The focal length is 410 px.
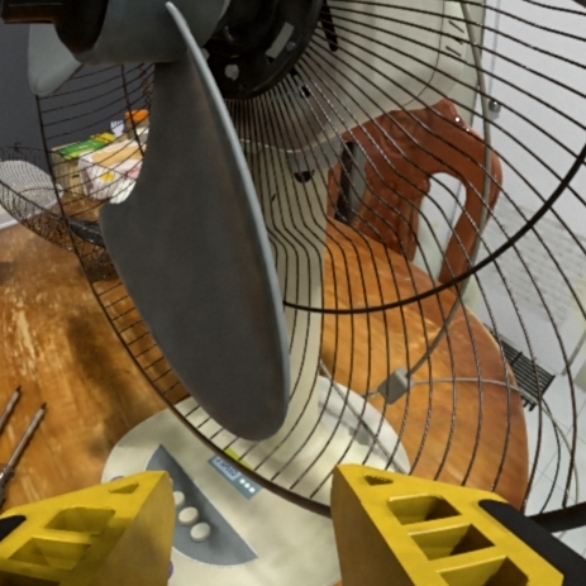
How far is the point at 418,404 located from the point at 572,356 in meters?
1.585

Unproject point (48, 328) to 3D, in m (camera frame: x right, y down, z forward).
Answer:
(-0.345, 0.044, 0.511)

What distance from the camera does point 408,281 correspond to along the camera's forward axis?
0.676m

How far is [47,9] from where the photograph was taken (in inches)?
3.93

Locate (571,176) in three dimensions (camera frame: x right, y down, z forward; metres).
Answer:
(0.080, -0.035, 0.098)

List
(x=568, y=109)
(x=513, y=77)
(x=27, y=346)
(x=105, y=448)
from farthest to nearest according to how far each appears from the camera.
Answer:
1. (x=513, y=77)
2. (x=568, y=109)
3. (x=27, y=346)
4. (x=105, y=448)

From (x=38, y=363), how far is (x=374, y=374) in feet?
1.389

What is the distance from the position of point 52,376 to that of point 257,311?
43.8cm

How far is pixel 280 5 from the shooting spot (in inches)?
5.54

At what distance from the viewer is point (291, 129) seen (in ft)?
0.548

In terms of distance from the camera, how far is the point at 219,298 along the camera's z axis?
0.148 metres

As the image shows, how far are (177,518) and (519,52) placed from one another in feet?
6.060

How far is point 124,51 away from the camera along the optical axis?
0.394 feet

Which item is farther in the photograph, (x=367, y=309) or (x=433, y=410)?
(x=433, y=410)

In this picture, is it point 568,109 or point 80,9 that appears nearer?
point 80,9

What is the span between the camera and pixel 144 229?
206 millimetres

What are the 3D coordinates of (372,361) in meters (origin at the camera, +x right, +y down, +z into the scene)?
(0.100, 0.083, 0.503)

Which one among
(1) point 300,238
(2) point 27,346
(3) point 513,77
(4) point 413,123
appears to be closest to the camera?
(1) point 300,238

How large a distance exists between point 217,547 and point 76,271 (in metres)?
0.554

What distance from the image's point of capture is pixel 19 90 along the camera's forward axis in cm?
123.6

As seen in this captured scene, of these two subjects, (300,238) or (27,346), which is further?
(27,346)

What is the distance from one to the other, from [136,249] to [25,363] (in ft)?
1.178

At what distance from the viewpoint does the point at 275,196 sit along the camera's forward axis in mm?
214
